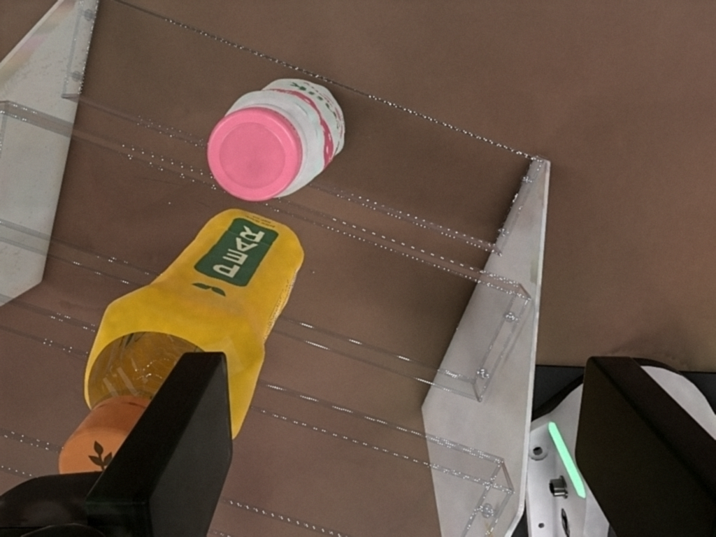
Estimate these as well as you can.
Please report the distance between the lens and the surface at 317,66. Answer: 42.8 centimeters.
need distance the surface at 710,8 to the surface at 317,66 Answer: 28.6 centimeters.
which is nearer, the surface at 622,325 or the surface at 184,531 Answer: The surface at 184,531.
From the camera, how far is the surface at 710,8? Answer: 41.2 centimeters.
What's the distance between the surface at 170,325 and the surface at 622,325? Answer: 40.6 centimeters.
